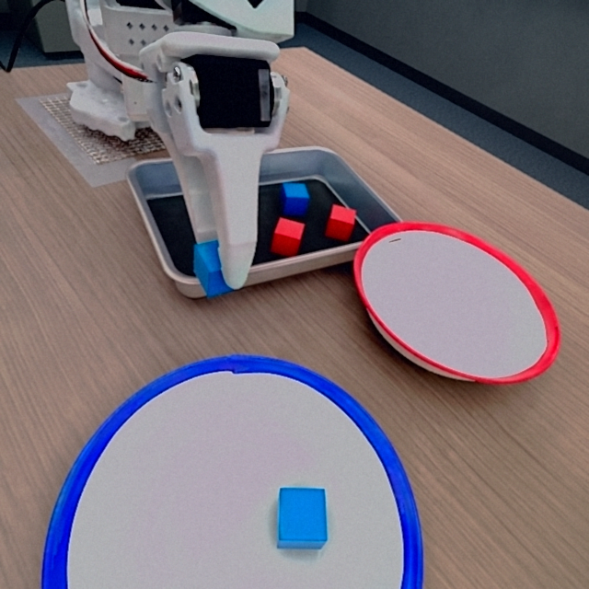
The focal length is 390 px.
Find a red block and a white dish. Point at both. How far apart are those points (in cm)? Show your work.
Red block: pixel (340, 218), depth ≈ 31.7 cm
White dish: pixel (455, 329), depth ≈ 28.0 cm
Offset in the image plane ≈ 11.6 cm
Depth offset = 31.7 - 28.0 = 3.7 cm
Total distance = √(offset in the image plane² + depth offset²) = √(11.6² + 3.7²) = 12.2 cm
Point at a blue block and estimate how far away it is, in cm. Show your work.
Pixel: (308, 534)
Edges: (302, 487), (302, 549)
Size in pixels = 549 - 487 = 62 px
Physical size ≈ 2.5 cm
Distance = focal length × physical size / size in pixels = 390 × 2.5 / 62 = 15.7 cm
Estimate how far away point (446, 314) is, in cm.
29.0
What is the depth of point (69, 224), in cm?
28.8
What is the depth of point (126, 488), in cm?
16.8
